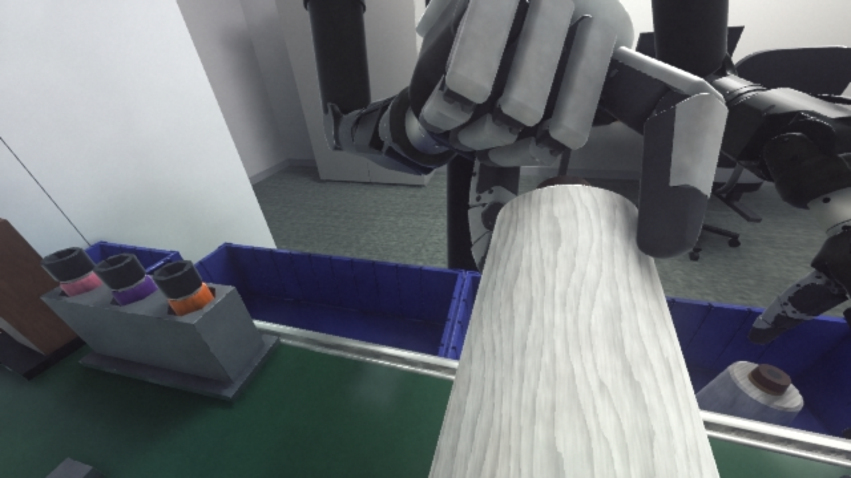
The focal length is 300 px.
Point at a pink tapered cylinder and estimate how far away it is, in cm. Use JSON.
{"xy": [57, 263], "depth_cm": 24.5}
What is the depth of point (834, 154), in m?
0.278
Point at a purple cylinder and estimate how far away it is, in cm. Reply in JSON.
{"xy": [136, 284], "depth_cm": 24.7}
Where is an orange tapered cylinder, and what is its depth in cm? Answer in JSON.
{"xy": [186, 283], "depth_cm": 22.5}
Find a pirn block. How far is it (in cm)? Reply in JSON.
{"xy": [224, 340], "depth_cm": 24.9}
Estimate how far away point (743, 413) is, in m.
0.313
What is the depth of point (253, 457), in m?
0.220
